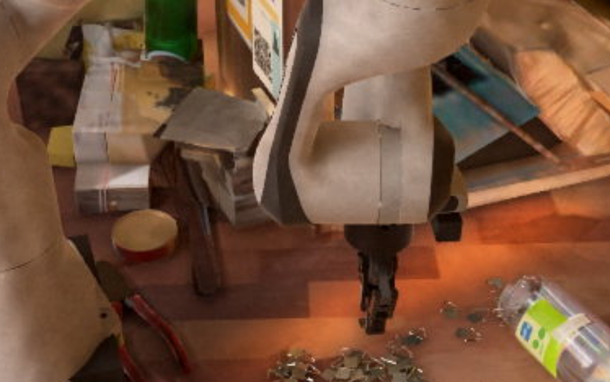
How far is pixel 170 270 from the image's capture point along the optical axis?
1.315 m

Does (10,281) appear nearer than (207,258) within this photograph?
Yes

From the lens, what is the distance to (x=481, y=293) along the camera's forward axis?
1281mm

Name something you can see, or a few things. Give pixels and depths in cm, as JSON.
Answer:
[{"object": "flat carton", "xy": [100, 93], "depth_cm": 147.7}, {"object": "round lid", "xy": [154, 239], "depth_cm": 132.3}, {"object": "small white carton", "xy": [92, 182], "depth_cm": 139.2}, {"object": "paper parcels", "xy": [517, 30], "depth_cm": 129.6}]

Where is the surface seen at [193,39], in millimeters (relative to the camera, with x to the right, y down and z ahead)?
(-154, -208, 1486)

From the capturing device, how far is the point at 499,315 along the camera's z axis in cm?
123.6

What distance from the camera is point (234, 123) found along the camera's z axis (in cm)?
134.9

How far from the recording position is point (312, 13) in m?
0.828

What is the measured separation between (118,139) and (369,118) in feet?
1.590

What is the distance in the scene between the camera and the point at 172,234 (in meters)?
1.330

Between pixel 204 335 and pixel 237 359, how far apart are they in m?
0.055

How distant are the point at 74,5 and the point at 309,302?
0.604 meters

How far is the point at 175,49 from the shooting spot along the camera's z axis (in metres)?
1.475

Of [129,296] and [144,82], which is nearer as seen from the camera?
[129,296]

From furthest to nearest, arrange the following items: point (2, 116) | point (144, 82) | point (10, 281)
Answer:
point (144, 82) > point (10, 281) > point (2, 116)

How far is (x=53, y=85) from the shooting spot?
4.974 feet

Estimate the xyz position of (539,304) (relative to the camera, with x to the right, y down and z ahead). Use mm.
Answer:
(250, 121, 1156)

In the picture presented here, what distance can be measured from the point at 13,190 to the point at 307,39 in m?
0.260
